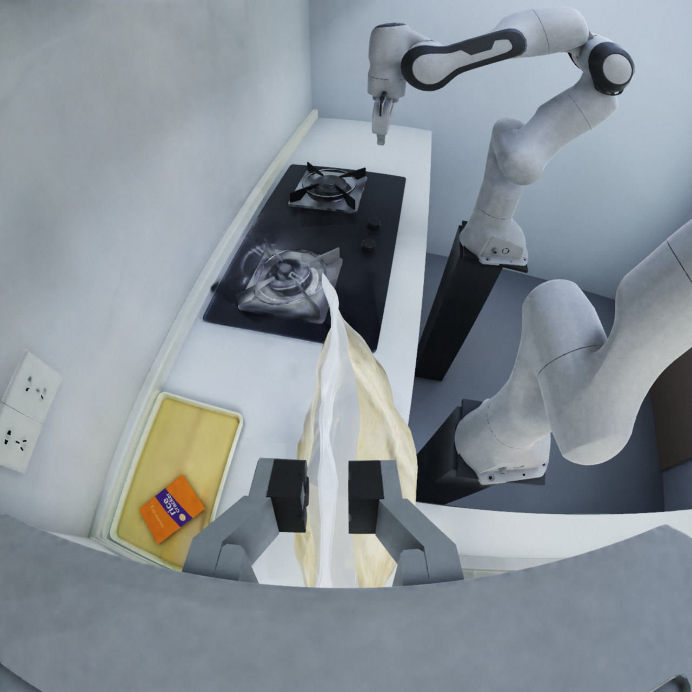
Depth estimate for the stove at x=243, y=298, please. (in cm) Return JSON. -> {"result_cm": 81.7}
distance camera the orange snack packet at x=161, y=511
(in cm) Return JSON. -> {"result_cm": 56.6}
depth from camera for point x=350, y=225
(in cm) Return JSON. -> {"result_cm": 99.8}
Determine whether the white wall sockets at x=31, y=378 is located at a distance greater than 90 cm from the camera. Return JSON. -> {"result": false}
What depth would a depth sensor at the camera report for point x=530, y=376 (cm)? Return JSON. -> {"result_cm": 44.4}
depth from camera for point x=210, y=433
(in cm) Return JSON. -> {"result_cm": 66.8}
How far apart are the stove at x=243, y=298 and point x=530, y=376 in real space, point to point (cm)? Return JSON. -> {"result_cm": 64.6}
